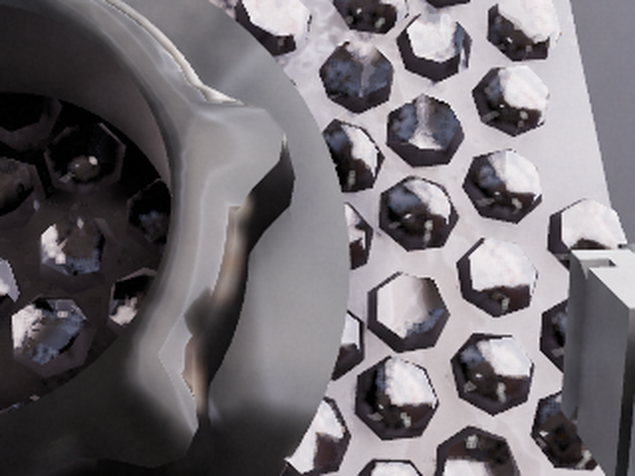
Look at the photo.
[request] What's the depth of point (419, 256) in this frame?
Options: 2.9 inches | 5.4 inches
[reply] 5.4 inches
[request] If I'm looking through this camera, how far away is point (258, 26)?
Options: 1.5 inches | 10.9 inches | 2.9 inches | 5.6 inches
[reply] 5.6 inches
[request] farther from camera: point (18, 112) or point (586, 330)?
Options: point (586, 330) | point (18, 112)
[reply] point (18, 112)
